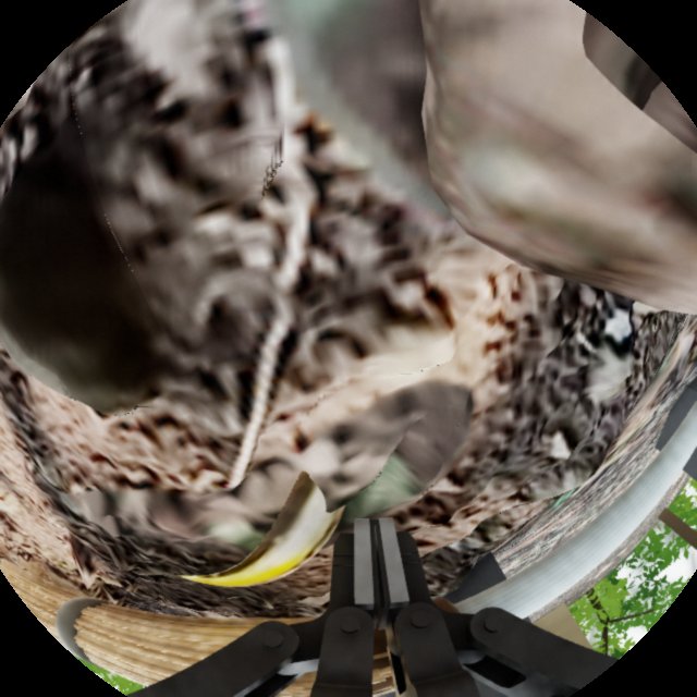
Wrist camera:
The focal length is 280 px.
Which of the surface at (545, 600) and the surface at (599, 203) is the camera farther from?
surface at (545, 600)

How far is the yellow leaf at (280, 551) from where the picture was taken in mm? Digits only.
80

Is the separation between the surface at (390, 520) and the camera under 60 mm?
No

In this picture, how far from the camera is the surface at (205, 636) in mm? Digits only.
69

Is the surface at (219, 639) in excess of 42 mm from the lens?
Yes

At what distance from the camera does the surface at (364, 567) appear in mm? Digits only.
65

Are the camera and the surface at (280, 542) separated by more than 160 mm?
No

